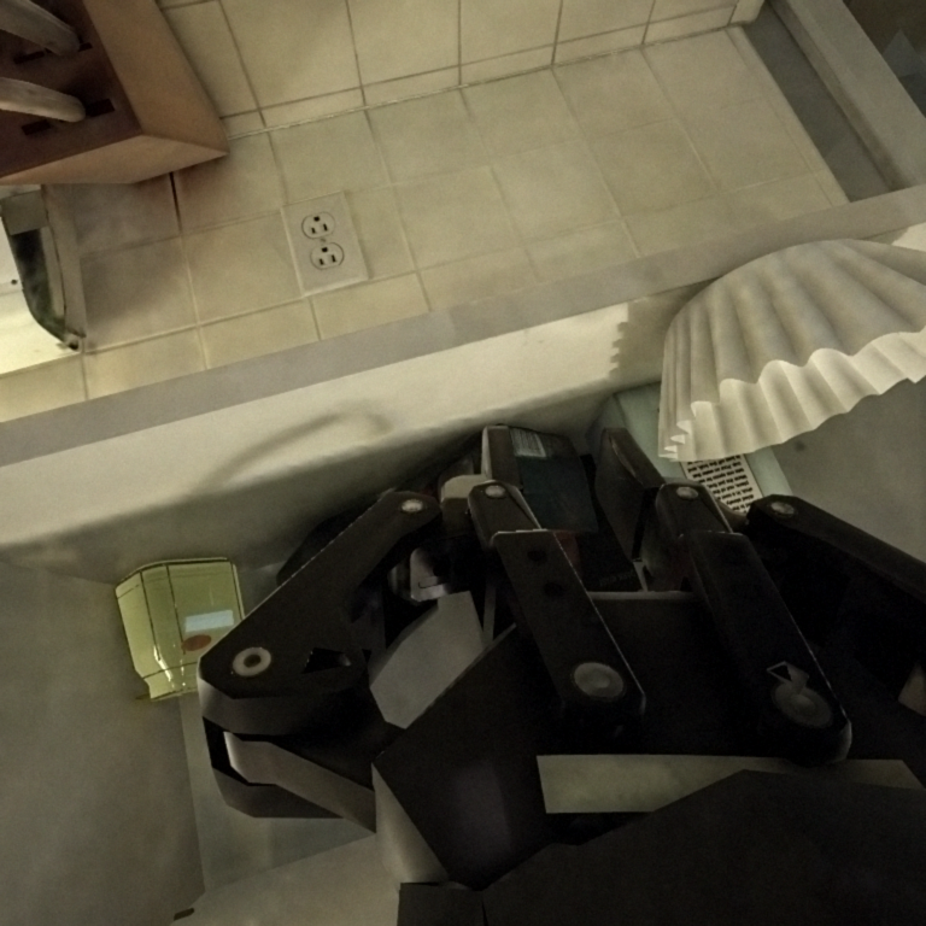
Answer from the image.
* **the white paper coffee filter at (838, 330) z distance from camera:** 20.7 cm
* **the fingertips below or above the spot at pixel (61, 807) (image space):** above
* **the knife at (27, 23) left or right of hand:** left
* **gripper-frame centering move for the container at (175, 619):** 20.8 cm to the left; 18.2 cm down
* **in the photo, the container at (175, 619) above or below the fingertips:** below
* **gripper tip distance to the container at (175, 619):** 31.0 cm
